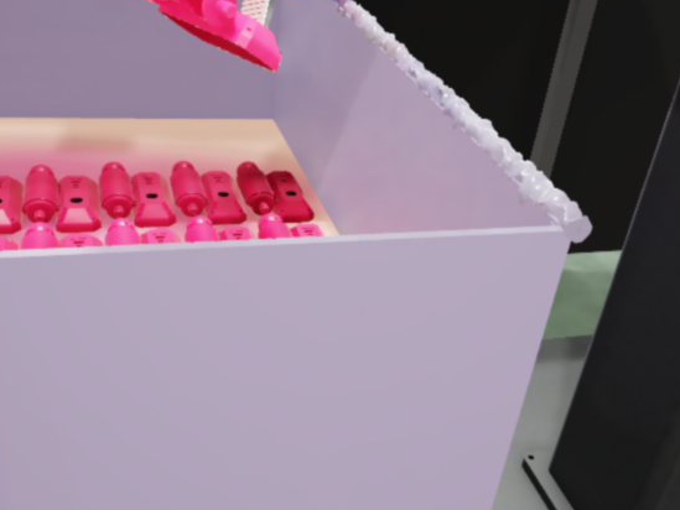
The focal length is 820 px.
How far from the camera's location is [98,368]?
41.3 centimetres

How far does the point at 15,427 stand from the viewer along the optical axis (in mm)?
418

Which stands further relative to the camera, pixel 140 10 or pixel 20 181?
pixel 140 10

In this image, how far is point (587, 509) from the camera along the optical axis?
76.3 centimetres

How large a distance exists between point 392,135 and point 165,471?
0.349m

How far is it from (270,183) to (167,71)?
0.237m

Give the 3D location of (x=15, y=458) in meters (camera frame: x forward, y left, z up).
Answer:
(0.428, 0.166, -0.105)

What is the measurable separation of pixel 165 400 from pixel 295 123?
60.0 centimetres

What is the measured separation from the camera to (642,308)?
0.672 m

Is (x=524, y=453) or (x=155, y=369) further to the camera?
(x=524, y=453)

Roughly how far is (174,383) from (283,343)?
0.060 meters

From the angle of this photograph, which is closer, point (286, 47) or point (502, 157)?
point (502, 157)

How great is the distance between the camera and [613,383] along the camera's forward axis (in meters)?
0.715

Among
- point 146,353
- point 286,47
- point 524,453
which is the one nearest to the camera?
point 146,353

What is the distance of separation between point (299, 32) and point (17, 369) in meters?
0.637

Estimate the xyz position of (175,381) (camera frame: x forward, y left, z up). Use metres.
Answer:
(0.431, 0.086, -0.066)

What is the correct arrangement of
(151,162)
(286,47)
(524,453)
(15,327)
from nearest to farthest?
1. (15,327)
2. (524,453)
3. (151,162)
4. (286,47)

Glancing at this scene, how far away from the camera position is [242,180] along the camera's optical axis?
88.2 centimetres

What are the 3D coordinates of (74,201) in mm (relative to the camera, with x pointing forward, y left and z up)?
(813, 258, 52)

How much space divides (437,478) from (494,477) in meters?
0.045

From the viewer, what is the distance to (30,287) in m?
0.379

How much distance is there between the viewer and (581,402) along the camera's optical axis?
0.765 m

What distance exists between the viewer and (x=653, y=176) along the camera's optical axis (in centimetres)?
65.1
